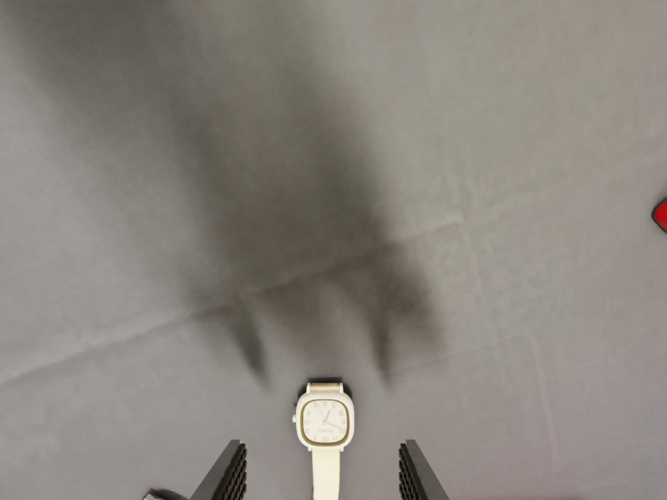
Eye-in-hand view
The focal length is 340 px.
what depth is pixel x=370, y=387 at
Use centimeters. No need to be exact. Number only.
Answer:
21
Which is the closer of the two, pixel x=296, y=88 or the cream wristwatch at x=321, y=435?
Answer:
pixel x=296, y=88
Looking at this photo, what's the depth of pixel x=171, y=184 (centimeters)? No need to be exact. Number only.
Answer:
17
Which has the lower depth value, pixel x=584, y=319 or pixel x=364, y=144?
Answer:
pixel x=364, y=144
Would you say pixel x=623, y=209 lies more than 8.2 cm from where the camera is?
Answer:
yes
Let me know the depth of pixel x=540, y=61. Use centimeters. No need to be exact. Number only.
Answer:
16
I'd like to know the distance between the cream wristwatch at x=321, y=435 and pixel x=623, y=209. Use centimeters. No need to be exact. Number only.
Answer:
20
